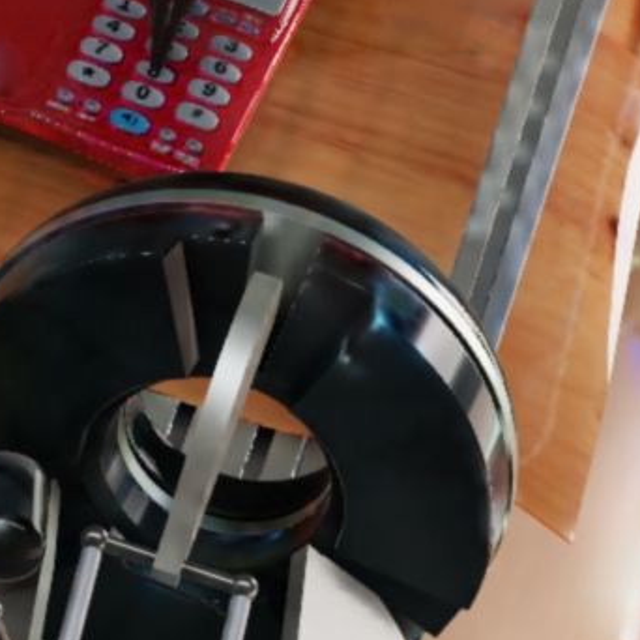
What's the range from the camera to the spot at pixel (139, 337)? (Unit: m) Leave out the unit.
1.7
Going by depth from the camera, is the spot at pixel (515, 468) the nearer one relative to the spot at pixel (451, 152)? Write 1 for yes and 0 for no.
1
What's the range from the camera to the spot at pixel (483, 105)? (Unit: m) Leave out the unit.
2.2
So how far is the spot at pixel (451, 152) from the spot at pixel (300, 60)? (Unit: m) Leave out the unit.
0.1
